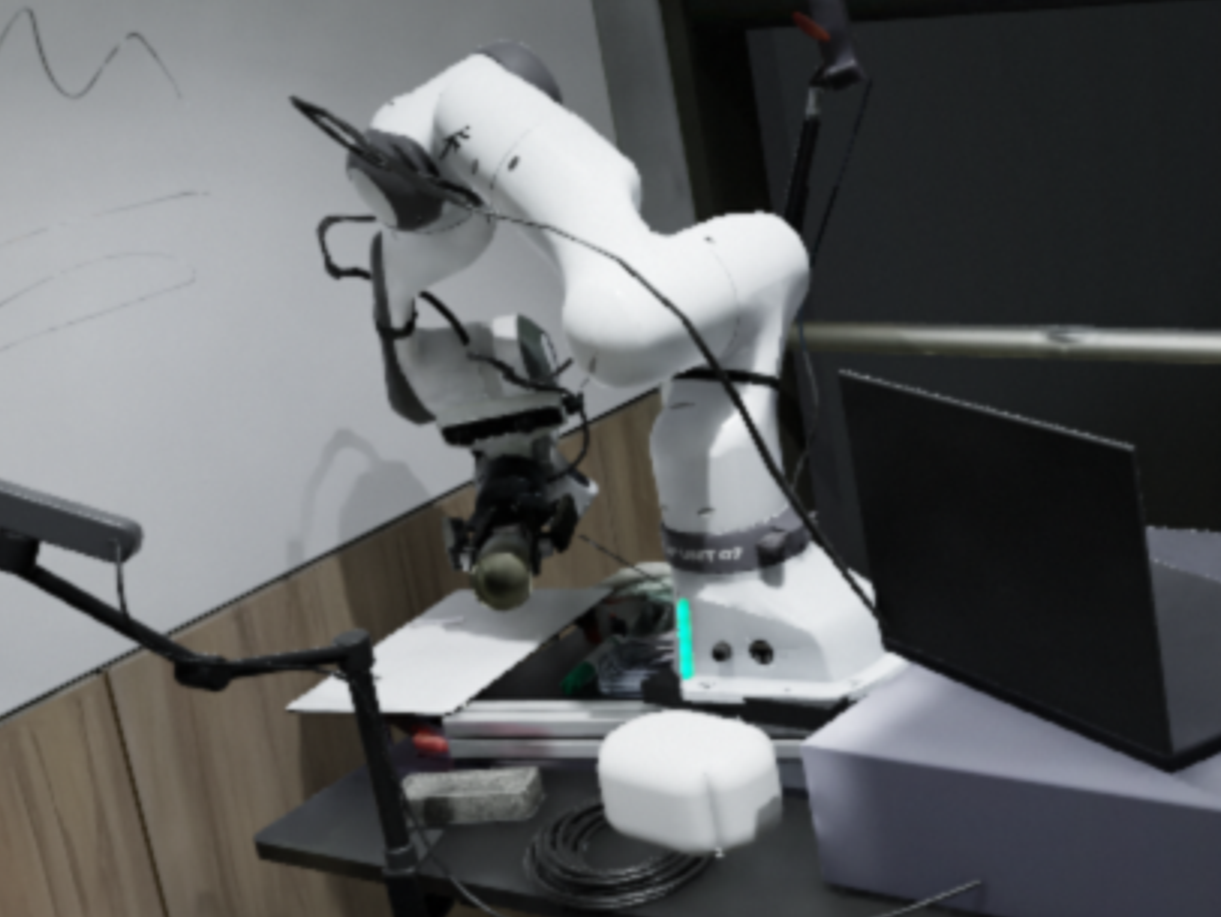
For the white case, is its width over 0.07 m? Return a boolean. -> True
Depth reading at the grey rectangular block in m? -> 2.1 m.
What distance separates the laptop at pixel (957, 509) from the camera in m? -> 1.8 m.
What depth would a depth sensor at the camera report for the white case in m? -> 1.9 m.
